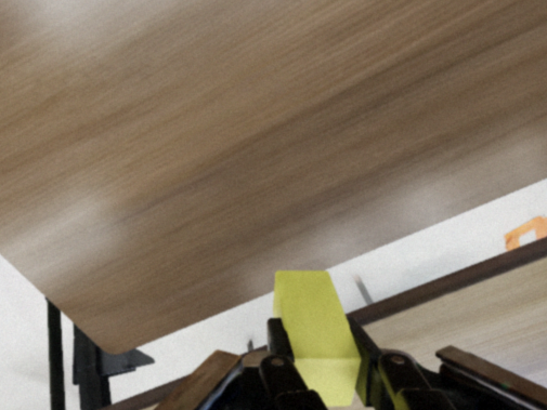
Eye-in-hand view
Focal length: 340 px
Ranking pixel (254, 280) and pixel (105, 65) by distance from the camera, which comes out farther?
Pixel (254, 280).
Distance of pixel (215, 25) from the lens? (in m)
0.251 metres.
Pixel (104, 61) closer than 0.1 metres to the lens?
No.
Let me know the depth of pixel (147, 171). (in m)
0.290 metres from the camera.
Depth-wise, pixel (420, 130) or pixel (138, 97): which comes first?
Pixel (138, 97) is nearer the lens.
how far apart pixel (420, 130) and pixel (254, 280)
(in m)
Somewhere around 0.213 metres.
